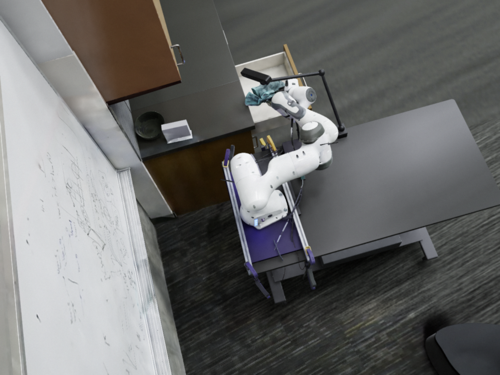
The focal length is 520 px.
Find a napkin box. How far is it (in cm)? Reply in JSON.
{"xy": [176, 134], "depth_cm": 270.4}
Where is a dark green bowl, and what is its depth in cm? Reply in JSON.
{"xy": [153, 124], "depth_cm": 278.9}
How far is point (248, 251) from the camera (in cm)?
234.9
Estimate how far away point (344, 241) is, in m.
2.372
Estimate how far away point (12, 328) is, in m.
1.179
